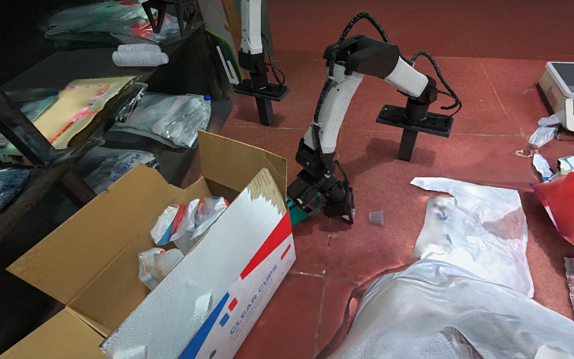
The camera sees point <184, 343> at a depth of 46.0 cm.
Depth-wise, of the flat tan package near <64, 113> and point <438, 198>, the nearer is the flat tan package near <64, 113>.
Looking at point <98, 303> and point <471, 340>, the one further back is point <98, 303>.
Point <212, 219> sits 62.1 cm from the camera.
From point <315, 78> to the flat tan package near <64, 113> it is 106.5 cm.
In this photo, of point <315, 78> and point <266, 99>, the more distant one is point <315, 78>.
